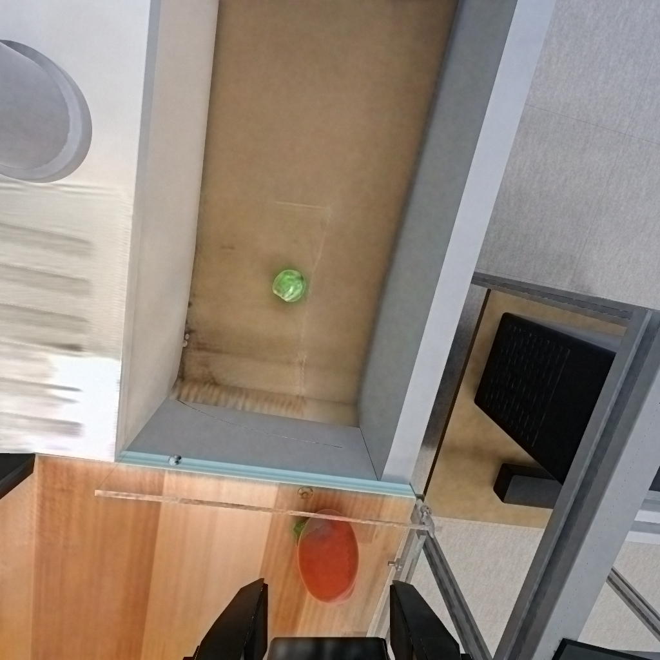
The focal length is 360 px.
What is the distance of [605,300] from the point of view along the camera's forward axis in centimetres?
33.7

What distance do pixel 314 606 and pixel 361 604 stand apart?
0.098 ft

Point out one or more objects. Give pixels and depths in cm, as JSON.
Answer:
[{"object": "red fruit", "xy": [336, 572], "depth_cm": 17.3}]

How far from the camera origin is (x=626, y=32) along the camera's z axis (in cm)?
64.8

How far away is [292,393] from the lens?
30.1 centimetres

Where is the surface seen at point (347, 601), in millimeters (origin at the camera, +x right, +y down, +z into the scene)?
(11, 171, 230)

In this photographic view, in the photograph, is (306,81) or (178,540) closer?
(178,540)

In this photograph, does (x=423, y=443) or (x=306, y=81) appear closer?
(x=306, y=81)

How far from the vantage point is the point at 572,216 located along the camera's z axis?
72.4cm

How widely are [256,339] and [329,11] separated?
22.6 centimetres

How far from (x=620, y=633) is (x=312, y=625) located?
1.37 metres

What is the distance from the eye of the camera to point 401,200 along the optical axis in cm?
27.3

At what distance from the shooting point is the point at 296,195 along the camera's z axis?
0.27 metres

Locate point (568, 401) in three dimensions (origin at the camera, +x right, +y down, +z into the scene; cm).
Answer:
(27.4, 8.3, 41.9)

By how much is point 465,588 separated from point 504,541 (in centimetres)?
16.9

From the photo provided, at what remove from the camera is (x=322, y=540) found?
0.18 m

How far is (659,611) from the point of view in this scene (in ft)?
3.43

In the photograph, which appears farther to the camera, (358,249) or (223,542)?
(358,249)
